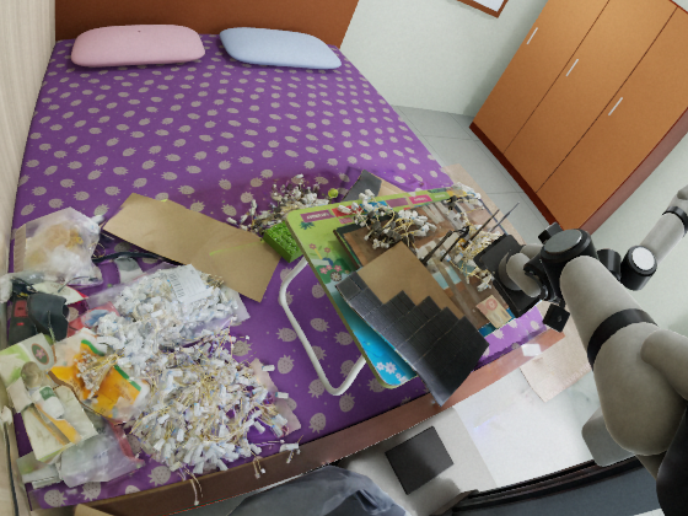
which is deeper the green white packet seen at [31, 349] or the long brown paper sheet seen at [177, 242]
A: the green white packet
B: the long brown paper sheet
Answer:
B
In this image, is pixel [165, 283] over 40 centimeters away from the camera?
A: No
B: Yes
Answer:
B
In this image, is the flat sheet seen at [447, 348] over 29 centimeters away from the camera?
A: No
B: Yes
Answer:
B
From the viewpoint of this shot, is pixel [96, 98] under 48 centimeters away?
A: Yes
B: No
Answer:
B
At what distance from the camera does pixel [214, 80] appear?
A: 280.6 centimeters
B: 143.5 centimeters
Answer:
B
